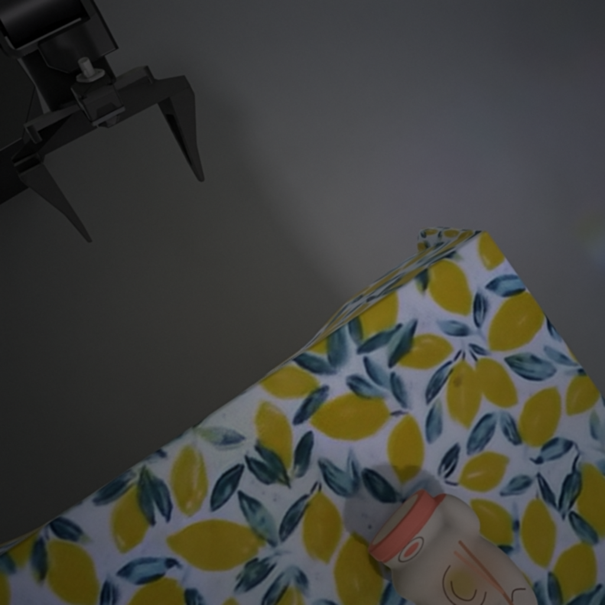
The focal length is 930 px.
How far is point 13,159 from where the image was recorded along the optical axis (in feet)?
2.37

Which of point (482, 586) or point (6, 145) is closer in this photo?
point (482, 586)

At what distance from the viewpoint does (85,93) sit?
616 mm

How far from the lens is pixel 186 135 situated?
72.4cm

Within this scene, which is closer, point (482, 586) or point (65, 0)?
point (65, 0)

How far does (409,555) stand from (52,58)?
51.7cm

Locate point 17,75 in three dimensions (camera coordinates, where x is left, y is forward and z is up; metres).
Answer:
(0.434, 1.410, 0.345)

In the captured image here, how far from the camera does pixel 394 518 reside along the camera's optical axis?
2.842ft

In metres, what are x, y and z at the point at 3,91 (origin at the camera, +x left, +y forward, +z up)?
(0.453, 1.402, 0.319)

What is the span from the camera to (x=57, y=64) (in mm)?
673

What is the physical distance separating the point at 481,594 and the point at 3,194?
1.07 meters

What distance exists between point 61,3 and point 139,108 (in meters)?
0.09

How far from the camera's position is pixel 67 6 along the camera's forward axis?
26.69 inches

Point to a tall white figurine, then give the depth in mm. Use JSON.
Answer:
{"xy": [460, 569], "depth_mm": 832}

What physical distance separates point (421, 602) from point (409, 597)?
0.01 metres

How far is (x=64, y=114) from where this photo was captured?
26.89 inches

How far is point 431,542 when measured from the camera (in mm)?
834

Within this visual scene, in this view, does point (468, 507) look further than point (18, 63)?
No
